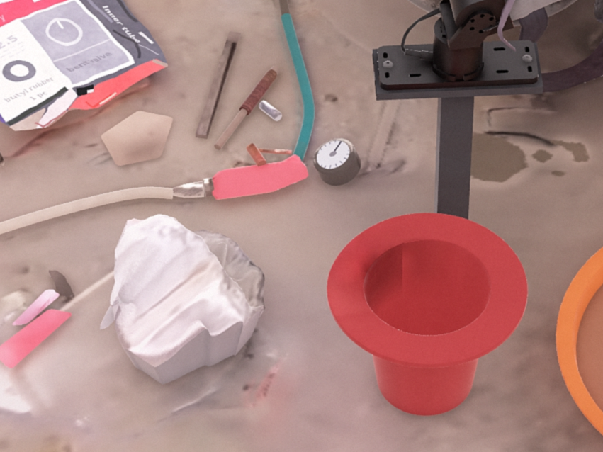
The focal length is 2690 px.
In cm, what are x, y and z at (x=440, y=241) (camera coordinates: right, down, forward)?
(17.6, 2.0, 342.2)

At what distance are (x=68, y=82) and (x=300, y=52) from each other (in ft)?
1.119

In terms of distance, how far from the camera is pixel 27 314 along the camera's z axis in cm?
358.2

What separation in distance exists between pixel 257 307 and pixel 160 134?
0.404 metres

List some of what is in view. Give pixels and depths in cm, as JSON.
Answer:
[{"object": "pink tyre inflator", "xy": [249, 176], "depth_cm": 371.3}, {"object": "beige air hose", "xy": [189, 190], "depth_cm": 370.9}, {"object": "red bucket", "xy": [449, 283], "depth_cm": 346.3}, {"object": "white stone block", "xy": [203, 303], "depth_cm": 347.2}]

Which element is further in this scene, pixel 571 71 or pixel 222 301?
pixel 571 71

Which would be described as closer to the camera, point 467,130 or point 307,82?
point 467,130

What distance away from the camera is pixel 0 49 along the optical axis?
390.3 centimetres

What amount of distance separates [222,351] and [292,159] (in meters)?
0.355

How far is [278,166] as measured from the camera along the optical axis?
3724 millimetres

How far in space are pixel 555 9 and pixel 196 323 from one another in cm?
73.4

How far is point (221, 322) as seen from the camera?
346.4 cm

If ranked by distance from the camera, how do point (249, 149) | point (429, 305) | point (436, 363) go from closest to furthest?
point (436, 363)
point (429, 305)
point (249, 149)

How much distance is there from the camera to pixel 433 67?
3386mm

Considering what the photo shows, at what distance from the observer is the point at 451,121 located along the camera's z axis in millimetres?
3451

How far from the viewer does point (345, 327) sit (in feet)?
10.911

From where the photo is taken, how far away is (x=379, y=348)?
10.838ft

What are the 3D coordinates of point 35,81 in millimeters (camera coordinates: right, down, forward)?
(-379, -205, 3831)
